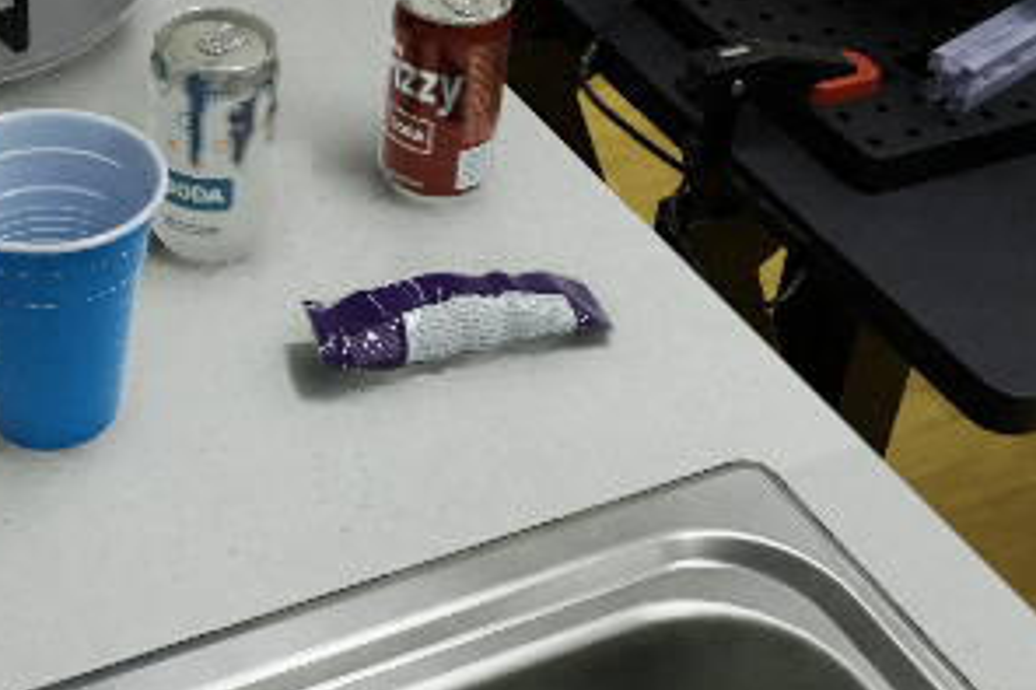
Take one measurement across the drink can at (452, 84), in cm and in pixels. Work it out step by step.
Physical span: about 5.6 cm
Opposite edges: (385, 78), (503, 89)
Span in the image = sqrt((503 - 385)^2 + (89 - 78)^2) = 119 px
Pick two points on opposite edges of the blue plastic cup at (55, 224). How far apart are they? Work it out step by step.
Physical span: about 12.9 cm
Opposite edges: (25, 109), (109, 423)
Span in the image = sqrt((109 - 25)^2 + (423 - 109)^2) = 325 px
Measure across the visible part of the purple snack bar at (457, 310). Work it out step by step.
Physical span: about 3.6 cm
Opposite edges: (450, 269), (465, 353)
Span in the image = sqrt((465 - 450)^2 + (353 - 269)^2) = 85 px
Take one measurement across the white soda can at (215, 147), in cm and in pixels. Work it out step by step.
Physical span: about 11.5 cm
Opposite edges: (215, 7), (215, 262)
Span in the image = 262 - 7 = 255 px
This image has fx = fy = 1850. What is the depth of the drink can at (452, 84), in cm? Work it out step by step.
Distance = focal length * physical span / span in the image = 1850 * 5.6 / 119 = 87.1 cm
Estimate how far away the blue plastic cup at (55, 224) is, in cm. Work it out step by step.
Distance = focal length * physical span / span in the image = 1850 * 12.9 / 325 = 73.4 cm
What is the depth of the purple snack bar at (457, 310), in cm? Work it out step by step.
Distance = focal length * physical span / span in the image = 1850 * 3.6 / 85 = 78.4 cm
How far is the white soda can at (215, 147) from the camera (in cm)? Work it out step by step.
Distance = focal length * physical span / span in the image = 1850 * 11.5 / 255 = 83.4 cm
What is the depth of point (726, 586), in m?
0.701
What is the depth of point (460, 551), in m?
0.700
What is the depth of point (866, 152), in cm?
94.8
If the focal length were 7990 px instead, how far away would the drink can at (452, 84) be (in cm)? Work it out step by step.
Distance = focal length * physical span / span in the image = 7990 * 5.6 / 119 = 376.0 cm
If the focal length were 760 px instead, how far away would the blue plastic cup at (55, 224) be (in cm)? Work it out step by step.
Distance = focal length * physical span / span in the image = 760 * 12.9 / 325 = 30.2 cm
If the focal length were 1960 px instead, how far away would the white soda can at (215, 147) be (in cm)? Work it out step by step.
Distance = focal length * physical span / span in the image = 1960 * 11.5 / 255 = 88.4 cm
